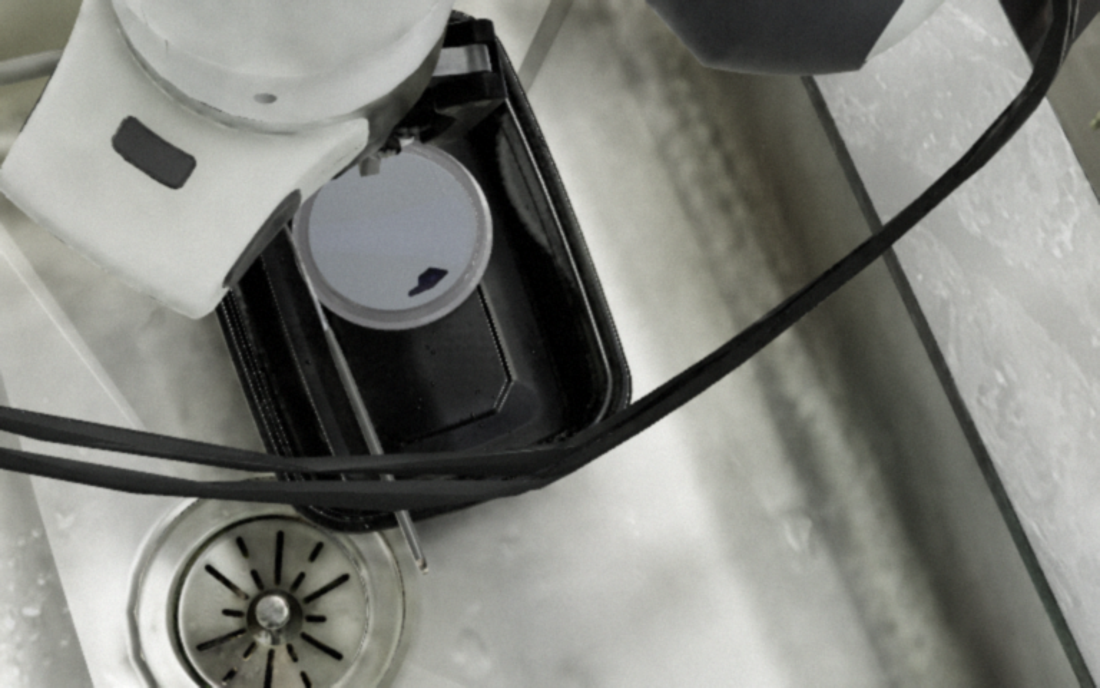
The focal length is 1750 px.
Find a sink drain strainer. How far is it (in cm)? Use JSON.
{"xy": [282, 627], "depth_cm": 78.1}
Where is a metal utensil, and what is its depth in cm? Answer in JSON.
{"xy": [345, 377], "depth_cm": 74.0}
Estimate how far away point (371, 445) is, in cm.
72.2
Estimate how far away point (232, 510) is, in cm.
77.4
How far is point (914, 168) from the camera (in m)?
0.68
